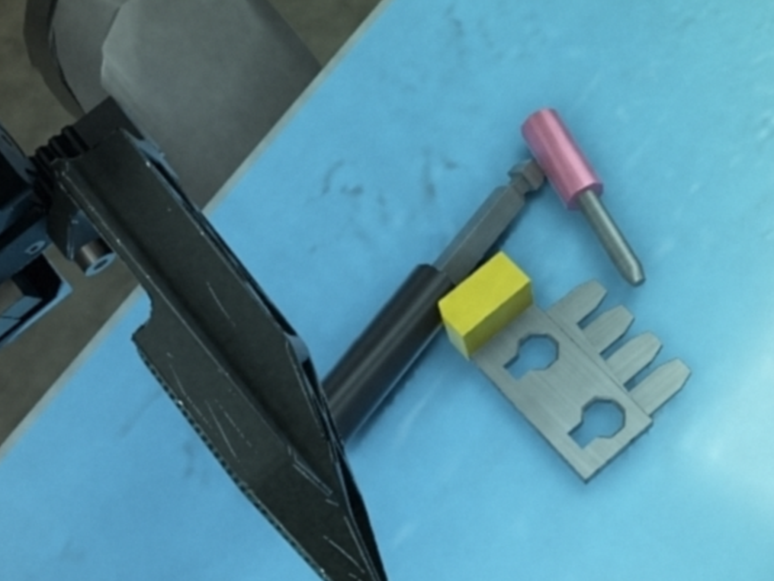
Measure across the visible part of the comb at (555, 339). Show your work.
Real size ≈ 5.7 cm
Endpoints: (484, 264), (644, 434)
Apparent size = √((644 - 484)² + (434 - 264)²) = 233 px
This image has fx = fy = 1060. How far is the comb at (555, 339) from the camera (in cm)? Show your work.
Distance = focal length · real size / apparent size = 1060 · 5.7 / 233 = 25.9 cm
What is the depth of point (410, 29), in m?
0.32
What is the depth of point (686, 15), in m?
0.31
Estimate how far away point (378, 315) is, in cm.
26.8
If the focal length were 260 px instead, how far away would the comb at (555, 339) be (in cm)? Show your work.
Distance = focal length · real size / apparent size = 260 · 5.7 / 233 = 6.4 cm
